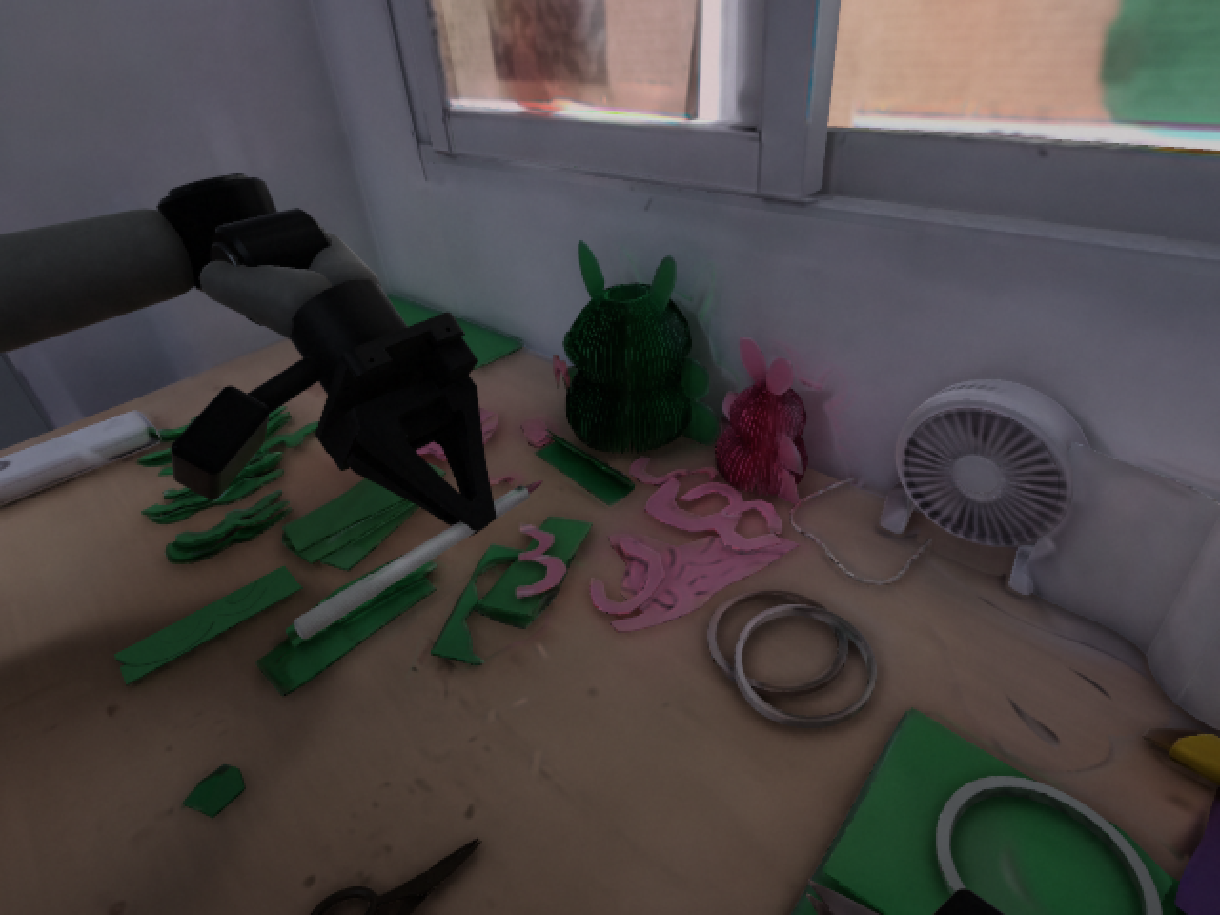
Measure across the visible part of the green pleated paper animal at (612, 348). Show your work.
True size ≈ 12.5 cm
Edge pixels: (552, 360), (689, 334)
Size in the image = sqrt((689 - 552)^2 + (360 - 334)^2) = 139 px
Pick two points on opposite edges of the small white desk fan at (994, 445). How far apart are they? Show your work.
True size ≈ 11.2 cm
Edge pixels: (956, 535), (1021, 385)
Size in the image = sqrt((1021 - 956)^2 + (535 - 385)^2) = 163 px
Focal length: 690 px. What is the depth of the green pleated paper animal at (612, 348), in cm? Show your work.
Depth = focal length * true size / size in the image = 690 * 12.5 / 139 = 62.1 cm
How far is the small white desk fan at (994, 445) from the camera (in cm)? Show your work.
Depth = focal length * true size / size in the image = 690 * 11.2 / 163 = 47.4 cm
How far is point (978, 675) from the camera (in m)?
0.411
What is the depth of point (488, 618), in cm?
48.1
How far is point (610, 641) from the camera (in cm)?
45.5
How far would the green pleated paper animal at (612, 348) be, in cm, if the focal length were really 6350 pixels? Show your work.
Depth = focal length * true size / size in the image = 6350 * 12.5 / 139 = 571.0 cm
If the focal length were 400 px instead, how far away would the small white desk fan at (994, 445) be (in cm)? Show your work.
Depth = focal length * true size / size in the image = 400 * 11.2 / 163 = 27.5 cm
